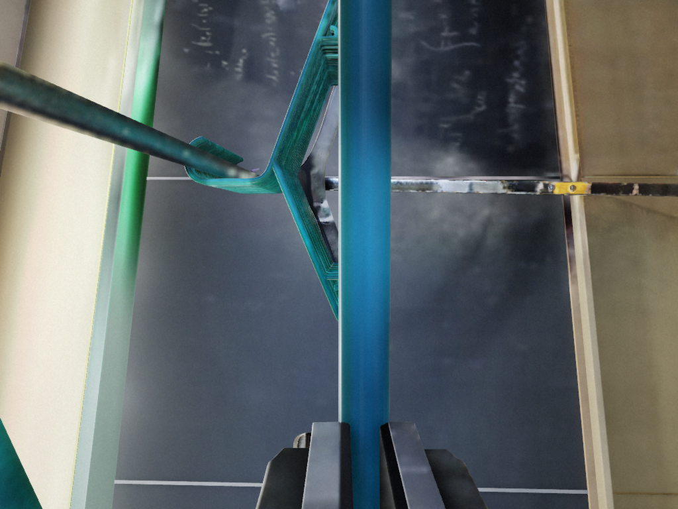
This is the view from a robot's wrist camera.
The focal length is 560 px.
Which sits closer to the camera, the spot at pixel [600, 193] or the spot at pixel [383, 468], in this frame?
The spot at pixel [383, 468].

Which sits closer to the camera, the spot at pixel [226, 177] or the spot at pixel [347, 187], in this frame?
The spot at pixel [347, 187].

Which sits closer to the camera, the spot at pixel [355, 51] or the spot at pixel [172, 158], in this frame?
The spot at pixel [355, 51].

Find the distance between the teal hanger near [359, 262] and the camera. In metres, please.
0.092 metres.

